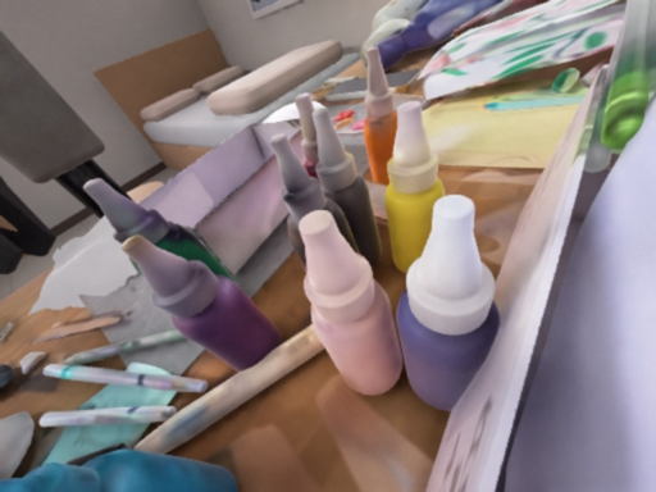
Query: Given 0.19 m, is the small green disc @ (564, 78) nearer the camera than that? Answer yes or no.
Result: no
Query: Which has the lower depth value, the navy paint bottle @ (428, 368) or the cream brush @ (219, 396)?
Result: the navy paint bottle
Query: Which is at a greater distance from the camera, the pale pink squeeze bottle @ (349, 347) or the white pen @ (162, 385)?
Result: the white pen
